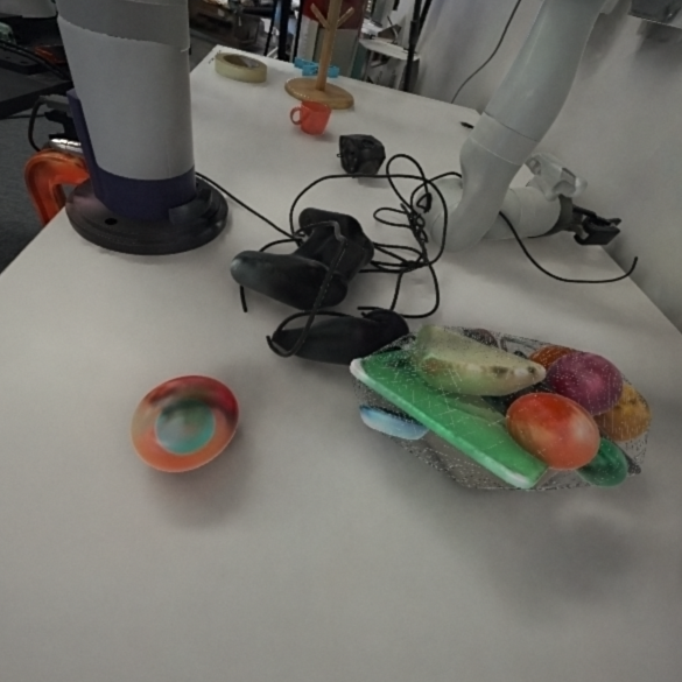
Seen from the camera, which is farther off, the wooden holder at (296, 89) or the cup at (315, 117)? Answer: The farther one is the wooden holder.
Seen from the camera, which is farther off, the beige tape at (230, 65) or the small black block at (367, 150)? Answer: The farther one is the beige tape.
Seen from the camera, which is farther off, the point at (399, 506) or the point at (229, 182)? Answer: The farther one is the point at (229, 182).
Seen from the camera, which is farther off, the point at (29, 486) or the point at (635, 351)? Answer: The farther one is the point at (635, 351).
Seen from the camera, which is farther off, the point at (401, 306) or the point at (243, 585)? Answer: The farther one is the point at (401, 306).
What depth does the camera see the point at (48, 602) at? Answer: About 18.0 centimetres from the camera.
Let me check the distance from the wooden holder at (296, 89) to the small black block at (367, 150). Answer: 36.9 centimetres
